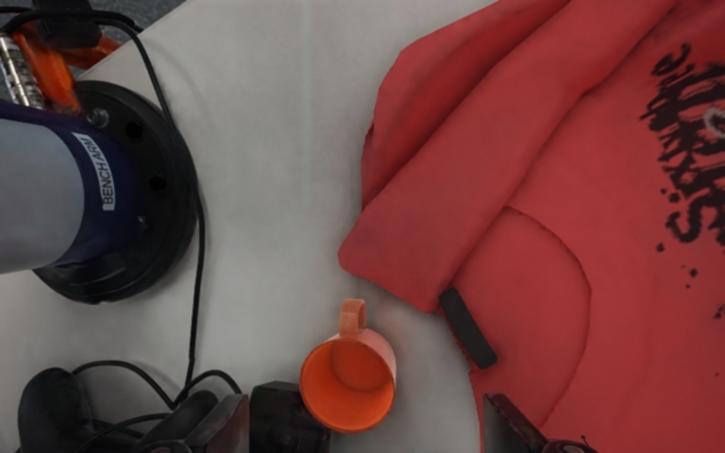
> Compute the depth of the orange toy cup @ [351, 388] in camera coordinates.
11.6 in from the camera.
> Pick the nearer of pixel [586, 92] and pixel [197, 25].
Pixel [586, 92], by the look of it.
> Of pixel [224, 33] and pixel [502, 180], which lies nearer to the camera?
Pixel [502, 180], by the look of it.
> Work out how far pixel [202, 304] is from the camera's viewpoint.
I'd estimate 12.4 in.
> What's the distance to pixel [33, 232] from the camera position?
8.9 in from the camera.
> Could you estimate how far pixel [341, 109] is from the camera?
Looks like 11.0 in.
